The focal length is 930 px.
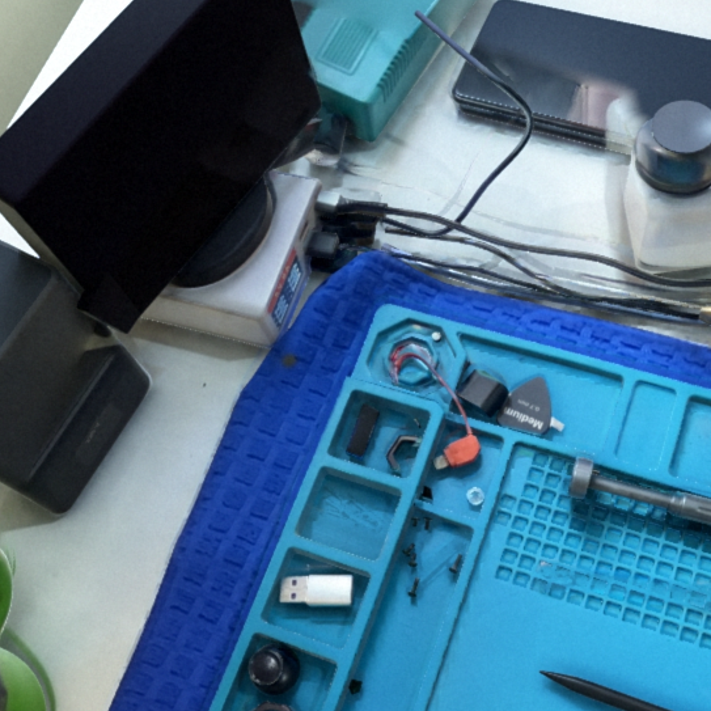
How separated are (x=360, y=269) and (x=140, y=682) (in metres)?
0.224

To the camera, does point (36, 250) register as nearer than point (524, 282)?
Yes

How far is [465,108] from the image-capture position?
0.520 meters

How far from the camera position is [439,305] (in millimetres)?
470

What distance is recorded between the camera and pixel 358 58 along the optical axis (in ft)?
1.669

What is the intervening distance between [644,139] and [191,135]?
0.663ft

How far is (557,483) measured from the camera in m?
0.421

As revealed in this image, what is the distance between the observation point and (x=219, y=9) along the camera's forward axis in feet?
1.245

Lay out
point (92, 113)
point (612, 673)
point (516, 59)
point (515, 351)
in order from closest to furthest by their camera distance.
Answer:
point (92, 113), point (612, 673), point (515, 351), point (516, 59)

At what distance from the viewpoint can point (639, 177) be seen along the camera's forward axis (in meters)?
0.425

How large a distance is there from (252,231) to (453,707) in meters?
0.238

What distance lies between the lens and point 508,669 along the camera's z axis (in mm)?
387

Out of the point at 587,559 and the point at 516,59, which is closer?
the point at 587,559

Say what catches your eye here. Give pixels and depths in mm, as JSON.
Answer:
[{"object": "white flat box", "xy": [259, 312], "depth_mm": 449}, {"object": "white bottle", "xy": [672, 238], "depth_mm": 434}]

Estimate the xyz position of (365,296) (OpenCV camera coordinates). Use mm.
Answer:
(5, -30, 477)

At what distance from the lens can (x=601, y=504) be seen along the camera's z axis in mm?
411

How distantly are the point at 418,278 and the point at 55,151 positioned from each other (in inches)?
7.64

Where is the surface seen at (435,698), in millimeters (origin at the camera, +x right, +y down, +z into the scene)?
(34, 146, 387)
